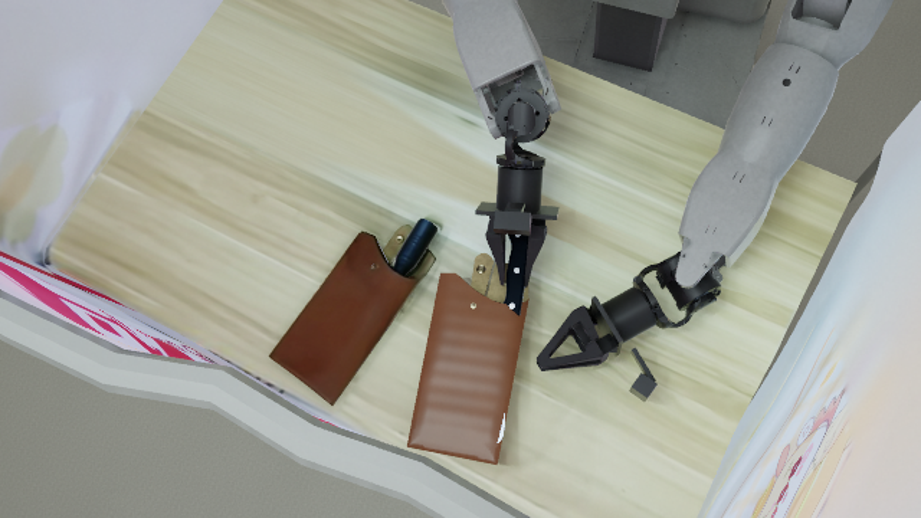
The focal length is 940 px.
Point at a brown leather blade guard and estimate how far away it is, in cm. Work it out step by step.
Position in the image: (465, 330)
Endpoints: (452, 456), (490, 256)
Apparent size = sqrt((490 - 452)^2 + (456 - 256)^2) = 204 px
Real size ≈ 26.6 cm
Depth = focal length * real size / apparent size = 940 * 26.6 / 204 = 122.6 cm
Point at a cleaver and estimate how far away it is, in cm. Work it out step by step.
Position in the image: (415, 239)
Endpoints: (398, 272), (430, 221)
Apparent size = sqrt((430 - 398)^2 + (272 - 221)^2) = 60 px
Real size ≈ 8.4 cm
Depth = focal length * real size / apparent size = 940 * 8.4 / 60 = 131.6 cm
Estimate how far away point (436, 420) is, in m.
1.180
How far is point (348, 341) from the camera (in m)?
1.293
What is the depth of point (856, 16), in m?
1.154
